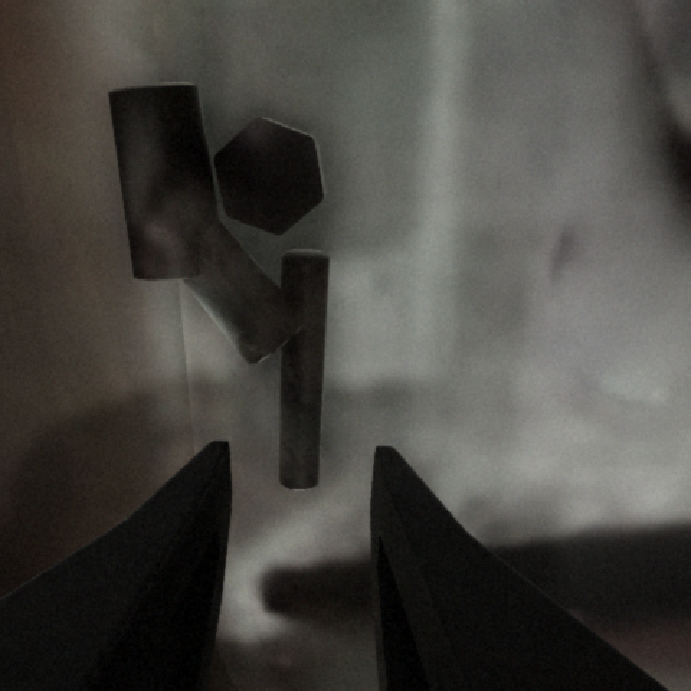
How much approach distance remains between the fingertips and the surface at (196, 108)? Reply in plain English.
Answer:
Something like 1.9 cm.
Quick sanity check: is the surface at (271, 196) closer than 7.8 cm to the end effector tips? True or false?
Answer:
True
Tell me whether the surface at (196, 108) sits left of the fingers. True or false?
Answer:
True
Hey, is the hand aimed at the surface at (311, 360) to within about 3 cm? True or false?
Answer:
True
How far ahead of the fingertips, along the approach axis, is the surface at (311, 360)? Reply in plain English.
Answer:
The surface at (311, 360): 1.0 cm.
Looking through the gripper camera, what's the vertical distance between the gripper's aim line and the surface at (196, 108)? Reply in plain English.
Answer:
Nudge it 5.6 cm up.
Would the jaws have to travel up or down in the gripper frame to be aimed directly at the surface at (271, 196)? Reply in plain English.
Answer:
It's up in the gripper's frame.
